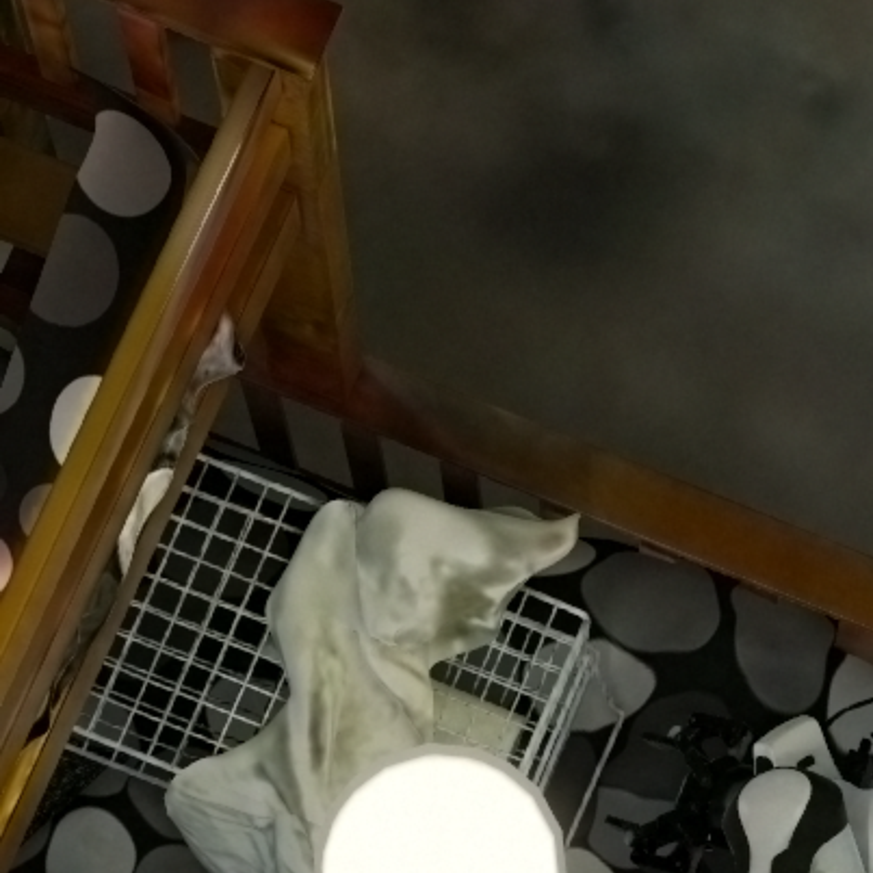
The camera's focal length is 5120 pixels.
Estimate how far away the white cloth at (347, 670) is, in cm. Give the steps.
Real size ≈ 17.3 cm
Opposite edges: (264, 612), (432, 729)
Size in the image = √((432 - 264)² + (729 - 612)²) = 205 px
Depth = focal length × real size / size in the image = 5120 × 17.3 / 205 = 432.1 cm
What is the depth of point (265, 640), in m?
4.300
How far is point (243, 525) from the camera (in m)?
4.705
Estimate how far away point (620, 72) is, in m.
5.667
